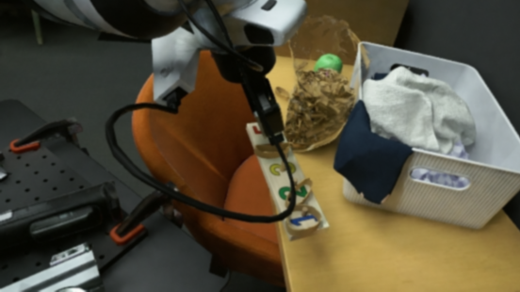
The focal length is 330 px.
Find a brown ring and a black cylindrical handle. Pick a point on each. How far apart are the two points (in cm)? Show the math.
Brown ring: at (316, 213), depth ≈ 42.3 cm
Black cylindrical handle: at (29, 223), depth ≈ 42.3 cm
Offset across the image ≈ 36.5 cm
Depth offset = 42.3 - 42.3 = 0.0 cm
Straight-line distance = √(offset across the image² + depth offset²) = √(36.5² + 0.0²) = 36.5 cm
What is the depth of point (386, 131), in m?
0.59
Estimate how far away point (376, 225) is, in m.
0.58
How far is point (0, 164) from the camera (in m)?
0.53
